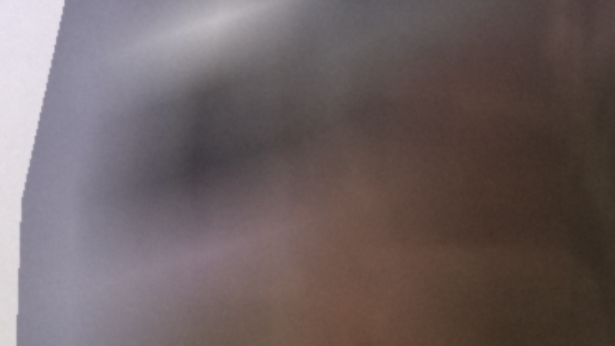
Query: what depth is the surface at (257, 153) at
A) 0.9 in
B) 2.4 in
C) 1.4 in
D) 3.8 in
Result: A
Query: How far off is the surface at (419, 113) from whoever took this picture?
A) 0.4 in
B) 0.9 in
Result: B
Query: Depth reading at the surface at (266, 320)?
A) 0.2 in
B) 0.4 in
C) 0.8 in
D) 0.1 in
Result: C
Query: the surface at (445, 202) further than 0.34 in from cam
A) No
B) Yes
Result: B
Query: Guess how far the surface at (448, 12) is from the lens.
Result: 0.9 in
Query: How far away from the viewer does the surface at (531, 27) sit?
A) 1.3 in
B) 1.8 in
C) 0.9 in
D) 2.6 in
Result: C
